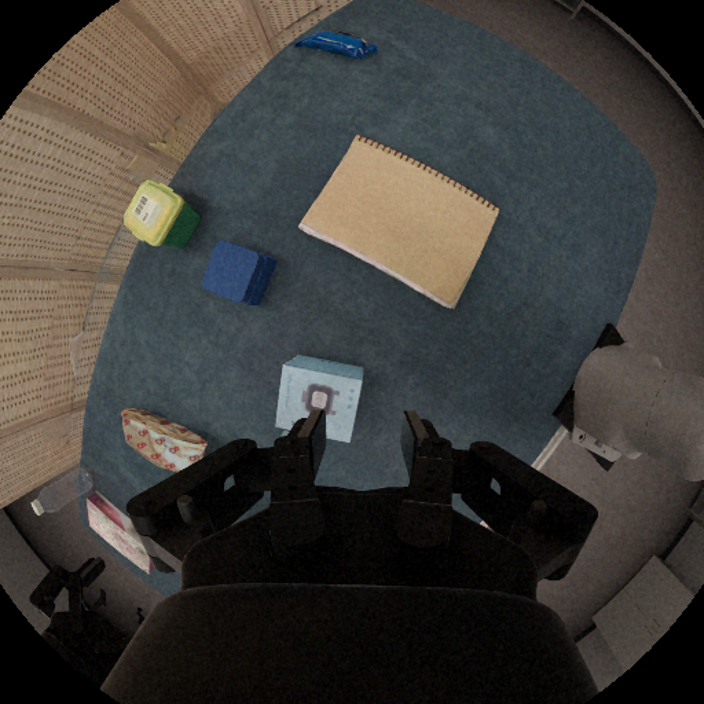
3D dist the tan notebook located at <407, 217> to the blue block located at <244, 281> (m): 0.203
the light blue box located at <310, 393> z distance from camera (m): 0.289
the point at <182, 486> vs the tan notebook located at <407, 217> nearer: point at <182, 486>
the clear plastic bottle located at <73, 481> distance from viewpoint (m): 0.368
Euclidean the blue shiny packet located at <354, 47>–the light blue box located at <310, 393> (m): 0.516
